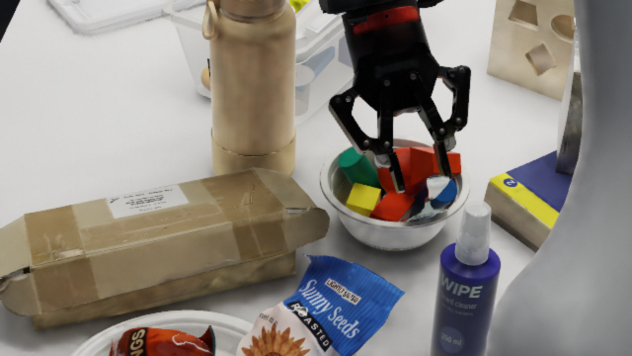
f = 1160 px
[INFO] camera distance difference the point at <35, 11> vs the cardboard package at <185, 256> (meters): 0.484
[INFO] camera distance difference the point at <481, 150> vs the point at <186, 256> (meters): 0.251
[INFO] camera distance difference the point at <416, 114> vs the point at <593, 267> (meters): 0.874
